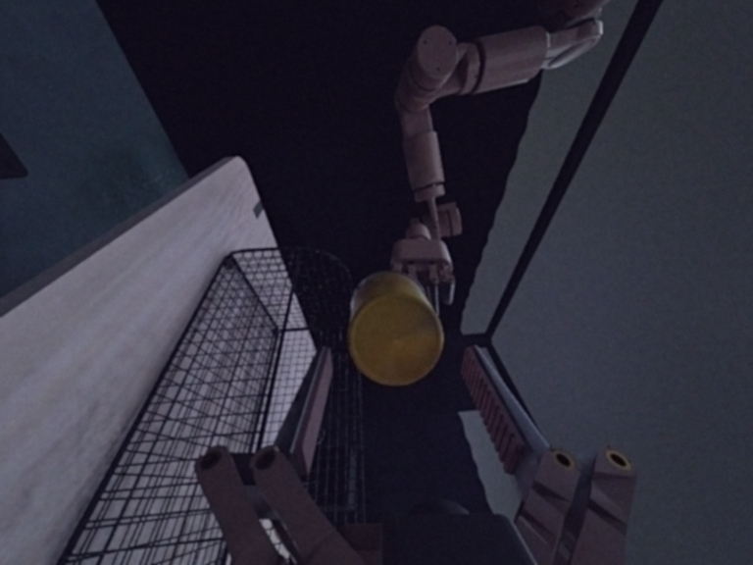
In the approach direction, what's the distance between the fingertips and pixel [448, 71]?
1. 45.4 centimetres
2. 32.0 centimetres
2. 32.0 centimetres
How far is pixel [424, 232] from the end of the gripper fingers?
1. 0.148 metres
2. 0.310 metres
2. 0.310 metres
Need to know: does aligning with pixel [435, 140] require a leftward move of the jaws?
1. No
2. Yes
1. No
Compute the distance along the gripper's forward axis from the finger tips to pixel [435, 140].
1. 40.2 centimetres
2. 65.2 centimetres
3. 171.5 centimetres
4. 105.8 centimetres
1. 40.2 centimetres
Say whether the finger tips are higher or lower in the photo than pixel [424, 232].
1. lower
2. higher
1. lower
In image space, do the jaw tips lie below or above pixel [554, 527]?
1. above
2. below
1. above
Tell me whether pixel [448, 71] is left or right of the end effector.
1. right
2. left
1. right
